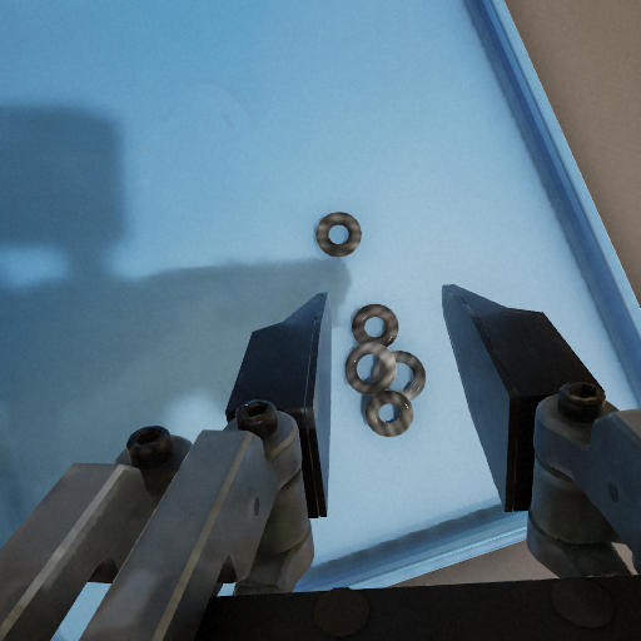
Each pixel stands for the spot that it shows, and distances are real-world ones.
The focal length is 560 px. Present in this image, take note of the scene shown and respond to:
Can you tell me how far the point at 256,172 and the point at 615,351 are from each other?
0.126 metres

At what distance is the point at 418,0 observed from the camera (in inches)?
7.43

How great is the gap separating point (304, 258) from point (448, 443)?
7.3 cm

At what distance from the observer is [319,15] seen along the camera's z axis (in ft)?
0.625

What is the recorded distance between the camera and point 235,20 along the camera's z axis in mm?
192

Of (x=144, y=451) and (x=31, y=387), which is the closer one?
(x=144, y=451)

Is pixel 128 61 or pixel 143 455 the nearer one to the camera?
pixel 143 455

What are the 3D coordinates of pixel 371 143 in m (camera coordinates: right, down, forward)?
(0.017, -0.058, 0.184)

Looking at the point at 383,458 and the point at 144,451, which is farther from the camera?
the point at 383,458

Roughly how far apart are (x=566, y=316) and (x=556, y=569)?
115 mm

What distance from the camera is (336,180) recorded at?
18.4 cm

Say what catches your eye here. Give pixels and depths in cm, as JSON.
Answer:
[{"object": "metal ring", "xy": [324, 247], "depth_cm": 17.8}]

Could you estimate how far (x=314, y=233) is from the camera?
18.2 centimetres

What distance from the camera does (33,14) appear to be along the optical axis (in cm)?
19.7

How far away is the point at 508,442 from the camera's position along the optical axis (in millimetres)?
79

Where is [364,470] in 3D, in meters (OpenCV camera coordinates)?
(0.014, 0.046, 0.173)

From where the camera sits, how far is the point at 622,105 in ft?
0.602

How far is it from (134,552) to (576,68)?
0.200 meters
